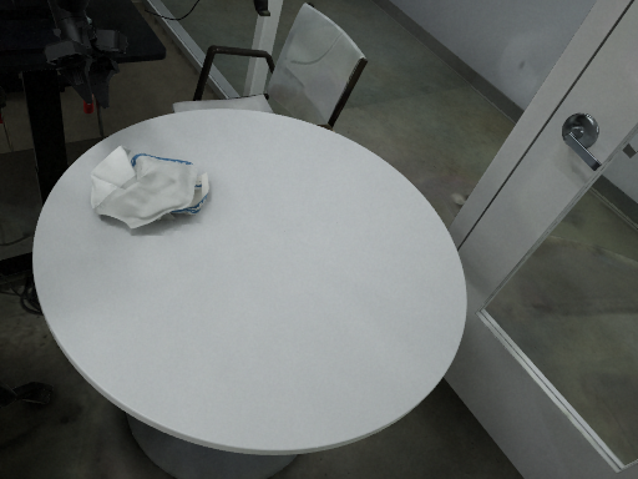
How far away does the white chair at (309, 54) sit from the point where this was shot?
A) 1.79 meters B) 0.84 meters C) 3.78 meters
A) 1.79 meters
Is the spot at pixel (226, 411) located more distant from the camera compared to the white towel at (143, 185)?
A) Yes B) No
B) No
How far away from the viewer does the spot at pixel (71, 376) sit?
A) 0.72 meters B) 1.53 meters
B) 1.53 meters
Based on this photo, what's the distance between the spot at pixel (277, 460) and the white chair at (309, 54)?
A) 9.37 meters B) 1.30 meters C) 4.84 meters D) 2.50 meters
B) 1.30 meters
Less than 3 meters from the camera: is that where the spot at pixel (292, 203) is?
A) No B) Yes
B) Yes
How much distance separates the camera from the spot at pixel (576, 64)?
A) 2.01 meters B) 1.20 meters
B) 1.20 meters
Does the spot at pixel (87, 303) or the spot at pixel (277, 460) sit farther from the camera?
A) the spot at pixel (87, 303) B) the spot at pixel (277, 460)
B) the spot at pixel (277, 460)
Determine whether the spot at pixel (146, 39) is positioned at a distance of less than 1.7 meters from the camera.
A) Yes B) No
A) Yes
